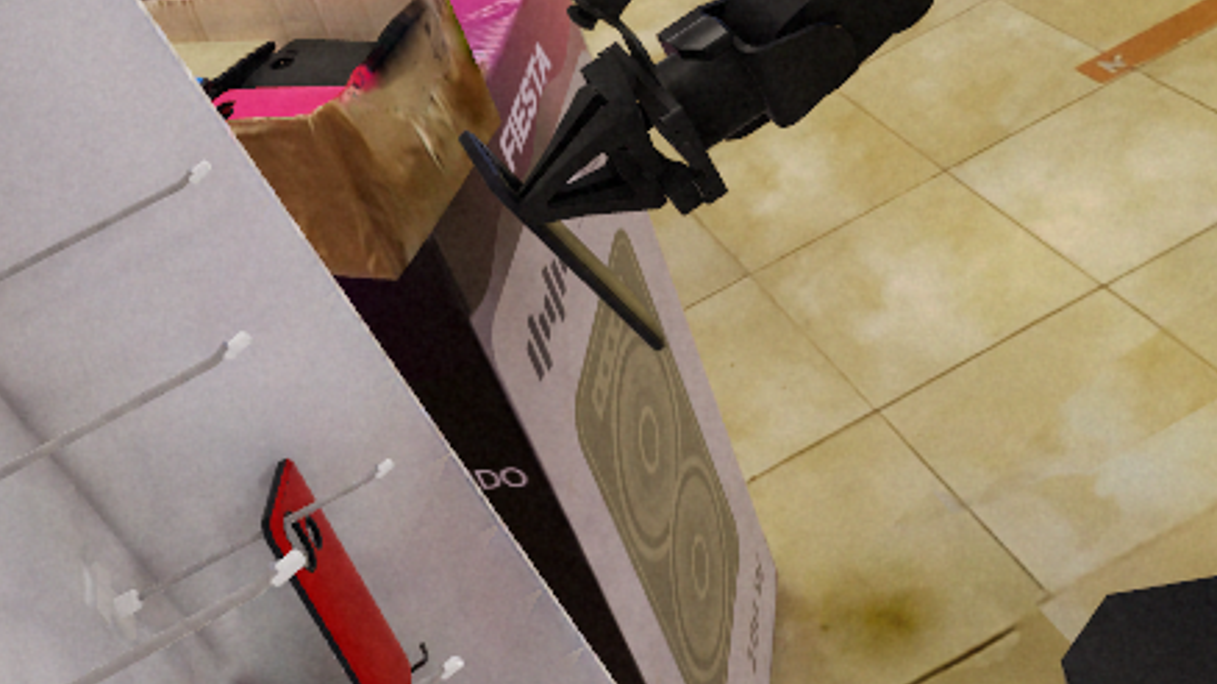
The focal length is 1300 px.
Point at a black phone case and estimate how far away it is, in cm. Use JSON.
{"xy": [557, 232], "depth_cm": 75.3}
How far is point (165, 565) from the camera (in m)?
0.793
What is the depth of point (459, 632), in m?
0.898
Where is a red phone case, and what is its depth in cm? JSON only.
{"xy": [357, 627], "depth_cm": 74.4}
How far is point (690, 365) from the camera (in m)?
1.455
